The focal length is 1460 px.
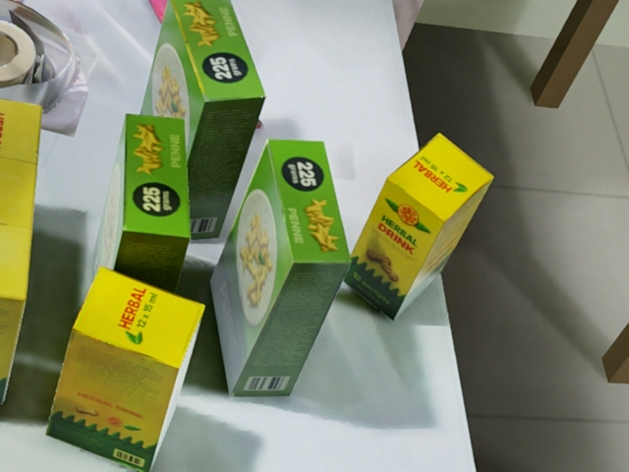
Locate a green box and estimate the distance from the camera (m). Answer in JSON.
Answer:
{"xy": [151, 249], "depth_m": 0.827}

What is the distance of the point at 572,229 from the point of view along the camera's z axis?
2155 mm

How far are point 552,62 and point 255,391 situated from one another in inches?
55.74

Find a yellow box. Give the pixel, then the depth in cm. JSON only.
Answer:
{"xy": [393, 274], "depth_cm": 98.4}

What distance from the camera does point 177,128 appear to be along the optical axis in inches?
34.25

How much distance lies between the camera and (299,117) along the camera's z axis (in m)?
1.109

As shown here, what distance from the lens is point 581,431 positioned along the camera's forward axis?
1.932 meters

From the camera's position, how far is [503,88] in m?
2.305

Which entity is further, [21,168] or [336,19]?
[336,19]

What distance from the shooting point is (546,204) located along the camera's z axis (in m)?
2.174

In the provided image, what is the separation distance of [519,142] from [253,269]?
1.390 meters

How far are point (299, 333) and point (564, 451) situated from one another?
109.0cm

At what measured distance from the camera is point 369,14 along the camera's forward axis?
1.202 meters

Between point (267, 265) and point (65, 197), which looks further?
point (65, 197)

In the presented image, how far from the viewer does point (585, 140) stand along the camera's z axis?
7.483 ft

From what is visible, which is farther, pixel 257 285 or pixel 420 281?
pixel 420 281

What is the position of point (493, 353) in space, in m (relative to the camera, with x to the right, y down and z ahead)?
(0.243, 0.159, 1.974)

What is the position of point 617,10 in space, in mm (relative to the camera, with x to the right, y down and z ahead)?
(494, -367, 2375)

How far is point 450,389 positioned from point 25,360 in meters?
0.285
